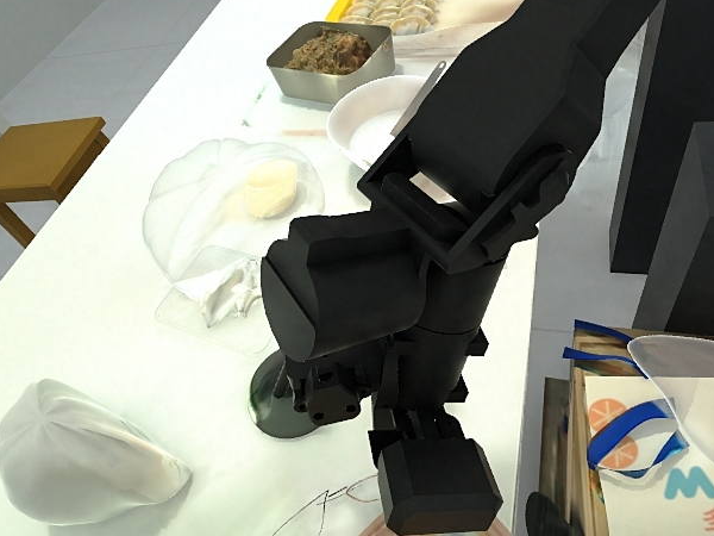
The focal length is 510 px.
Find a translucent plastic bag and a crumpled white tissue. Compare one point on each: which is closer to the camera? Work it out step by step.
Translucent plastic bag: pixel (101, 449), depth: about 39.7 cm
Crumpled white tissue: pixel (218, 293), depth: about 55.2 cm
Depths: 39.7 < 55.2
Closer: translucent plastic bag
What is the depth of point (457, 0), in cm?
85.1
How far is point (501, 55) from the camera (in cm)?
22.5
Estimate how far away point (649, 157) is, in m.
0.992
